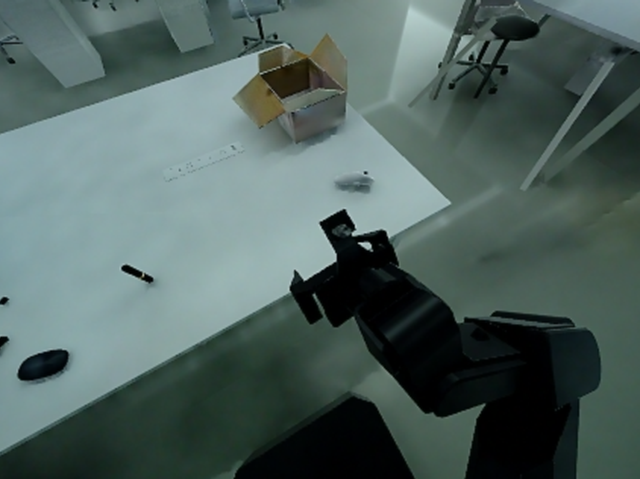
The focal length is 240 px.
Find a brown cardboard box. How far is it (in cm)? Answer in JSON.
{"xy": [305, 81], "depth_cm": 100.8}
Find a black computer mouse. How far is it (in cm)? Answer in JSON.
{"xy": [40, 367], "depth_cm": 54.8}
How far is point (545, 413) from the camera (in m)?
0.319
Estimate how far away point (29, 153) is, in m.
0.924
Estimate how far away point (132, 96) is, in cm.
107.4
